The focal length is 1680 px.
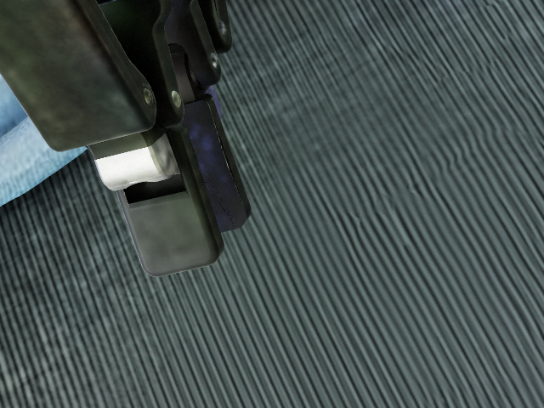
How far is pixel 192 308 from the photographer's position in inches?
21.44

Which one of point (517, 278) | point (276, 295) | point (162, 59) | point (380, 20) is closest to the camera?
point (162, 59)

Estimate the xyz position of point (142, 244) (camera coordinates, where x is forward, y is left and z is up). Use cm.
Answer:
(43.8, 3.4, -1.1)

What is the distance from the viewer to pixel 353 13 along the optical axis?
22.86 inches

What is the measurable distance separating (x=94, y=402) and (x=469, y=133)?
0.15 m

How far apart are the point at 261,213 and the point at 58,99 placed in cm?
16.7

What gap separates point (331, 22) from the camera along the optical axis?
58.2cm

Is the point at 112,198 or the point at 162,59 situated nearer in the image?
the point at 162,59

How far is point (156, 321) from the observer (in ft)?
1.80

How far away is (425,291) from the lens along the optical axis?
20.16 inches

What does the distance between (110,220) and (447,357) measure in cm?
14.0

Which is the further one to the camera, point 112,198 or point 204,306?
point 112,198

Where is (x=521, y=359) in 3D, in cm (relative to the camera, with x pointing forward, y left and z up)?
(48.7, -7.3, -4.5)

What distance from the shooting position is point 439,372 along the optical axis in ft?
1.63

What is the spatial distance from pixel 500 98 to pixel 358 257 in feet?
0.23

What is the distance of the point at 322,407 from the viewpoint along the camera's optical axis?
50.6 centimetres

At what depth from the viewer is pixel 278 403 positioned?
1.683 feet

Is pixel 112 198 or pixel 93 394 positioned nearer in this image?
pixel 93 394

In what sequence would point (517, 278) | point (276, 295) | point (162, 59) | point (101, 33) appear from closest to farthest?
point (101, 33) → point (162, 59) → point (517, 278) → point (276, 295)

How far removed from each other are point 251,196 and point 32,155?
0.08 metres

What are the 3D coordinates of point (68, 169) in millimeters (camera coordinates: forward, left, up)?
(598, 73, 12)

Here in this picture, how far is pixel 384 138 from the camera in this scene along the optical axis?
548 mm

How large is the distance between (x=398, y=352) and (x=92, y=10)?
0.17m
